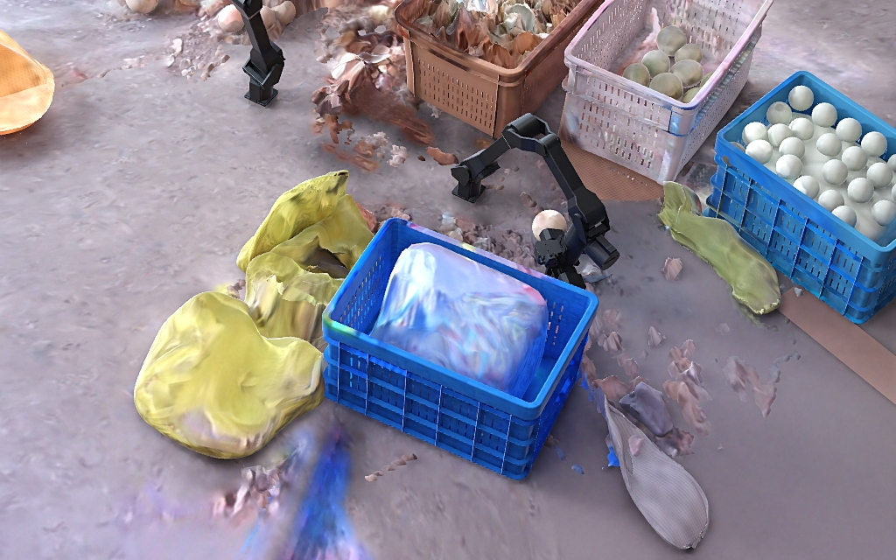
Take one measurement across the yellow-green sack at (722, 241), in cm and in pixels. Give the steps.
Real size ≈ 10.9 cm
Edge pixels: (703, 261), (734, 230)
Size in the image = √((734 − 703)² + (261 − 230)²) = 44 px
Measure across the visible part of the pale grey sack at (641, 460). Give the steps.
Real size ≈ 42.4 cm
Edge pixels: (590, 392), (700, 539)
Size in the image = √((700 − 590)² + (539 − 392)²) = 184 px
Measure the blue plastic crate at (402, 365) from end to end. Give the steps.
Real size ≈ 57.1 cm
Edge pixels: (337, 292), (568, 393)
Size in the image = √((568 − 337)² + (393 − 292)²) = 252 px
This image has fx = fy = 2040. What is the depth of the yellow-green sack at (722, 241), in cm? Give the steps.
Distance from the camera = focal length × real size / size in the image = 2040 × 10.9 / 44 = 505.4 cm
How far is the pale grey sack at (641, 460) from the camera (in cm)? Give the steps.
Distance from the camera = focal length × real size / size in the image = 2040 × 42.4 / 184 = 470.1 cm
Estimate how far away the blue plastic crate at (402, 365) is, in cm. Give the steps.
Distance from the camera = focal length × real size / size in the image = 2040 × 57.1 / 252 = 462.2 cm
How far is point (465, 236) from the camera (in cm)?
495.8
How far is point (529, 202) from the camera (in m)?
5.039
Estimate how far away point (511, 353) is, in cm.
439.1
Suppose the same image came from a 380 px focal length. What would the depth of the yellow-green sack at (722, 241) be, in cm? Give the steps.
Distance from the camera = focal length × real size / size in the image = 380 × 10.9 / 44 = 94.1 cm
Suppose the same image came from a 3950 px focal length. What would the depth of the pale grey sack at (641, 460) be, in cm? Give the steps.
Distance from the camera = focal length × real size / size in the image = 3950 × 42.4 / 184 = 910.2 cm
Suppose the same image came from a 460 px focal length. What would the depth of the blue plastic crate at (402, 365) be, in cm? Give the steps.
Distance from the camera = focal length × real size / size in the image = 460 × 57.1 / 252 = 104.2 cm
